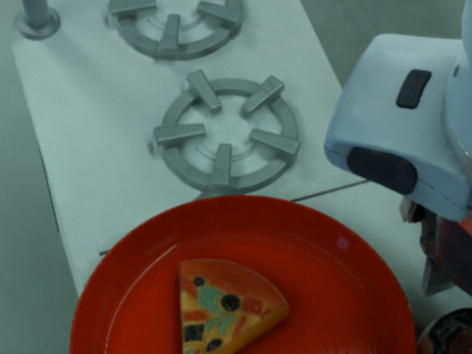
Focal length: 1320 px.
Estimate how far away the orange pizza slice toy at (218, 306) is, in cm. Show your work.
True span ≈ 5.8 cm
Edge pixels: (180, 306), (288, 306)
Span in pixels = 288 − 180 = 108 px
Distance = focal length × true span ÷ span in pixels = 1320 × 5.8 ÷ 108 = 70.9 cm
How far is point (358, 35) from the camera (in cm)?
191.6
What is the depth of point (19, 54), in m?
1.337
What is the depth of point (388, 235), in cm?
75.2
